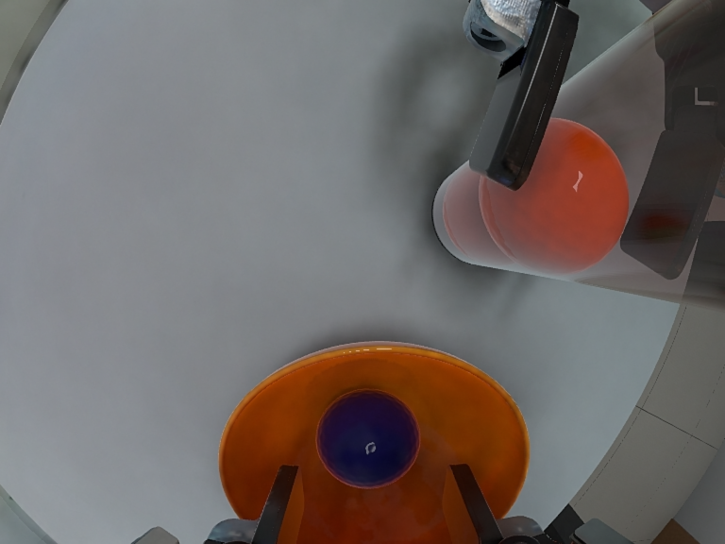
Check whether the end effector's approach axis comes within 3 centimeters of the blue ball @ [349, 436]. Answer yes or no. Yes
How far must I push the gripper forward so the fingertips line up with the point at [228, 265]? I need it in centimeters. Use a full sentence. For the fingertips to be even with the point at [228, 265], the arm must advance 5.0 centimeters.
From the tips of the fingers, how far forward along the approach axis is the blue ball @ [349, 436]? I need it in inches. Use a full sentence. In the pointing direction, the distance still to close between the jaws and the blue ball @ [349, 436] is 0.3 inches.
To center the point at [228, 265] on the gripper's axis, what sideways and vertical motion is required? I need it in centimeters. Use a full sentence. The in-plane displacement from the gripper axis to the point at [228, 265] amounts to 6.6 centimeters to the left and 7.3 centimeters up.
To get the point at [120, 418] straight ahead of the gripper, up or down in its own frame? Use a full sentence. In gripper coordinates, pointing straight at the point at [120, 418] requires the gripper to move down.
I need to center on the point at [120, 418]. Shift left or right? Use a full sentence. Relative to the end effector, the point at [120, 418] falls on the left.
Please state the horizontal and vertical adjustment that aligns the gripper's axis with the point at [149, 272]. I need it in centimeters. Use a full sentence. The in-plane displacement from the gripper axis to the point at [149, 272] amounts to 11.3 centimeters to the left and 7.0 centimeters up.
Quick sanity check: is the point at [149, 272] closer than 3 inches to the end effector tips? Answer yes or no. No
